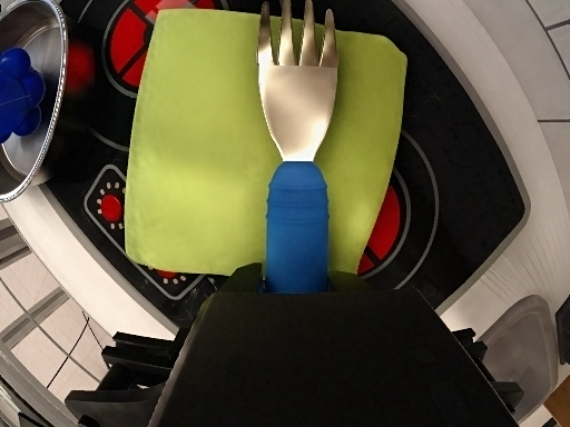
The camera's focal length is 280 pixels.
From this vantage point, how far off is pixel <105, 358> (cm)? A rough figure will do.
5 centimeters
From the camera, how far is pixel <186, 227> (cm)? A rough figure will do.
10 centimeters
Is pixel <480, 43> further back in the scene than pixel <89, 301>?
No
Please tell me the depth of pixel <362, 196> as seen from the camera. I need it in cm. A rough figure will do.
10 centimeters
